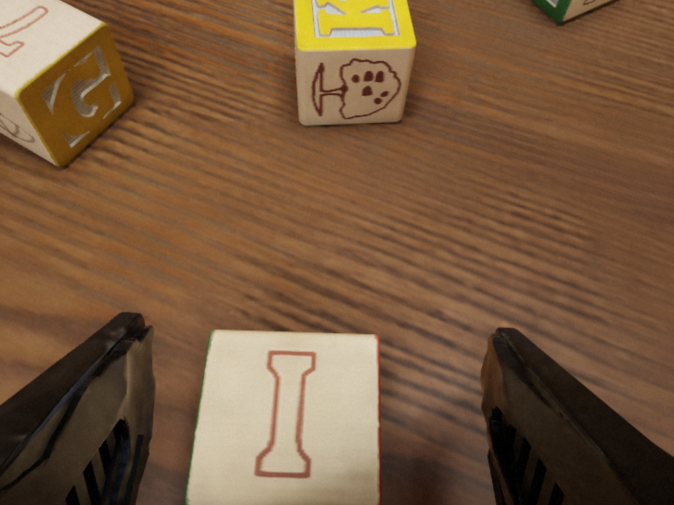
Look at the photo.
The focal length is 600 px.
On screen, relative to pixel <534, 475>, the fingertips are higher.
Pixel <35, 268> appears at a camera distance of 144 millimeters.
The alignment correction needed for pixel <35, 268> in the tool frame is 70 millimeters to the left and 17 millimeters down.
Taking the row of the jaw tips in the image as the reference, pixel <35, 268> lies above it.
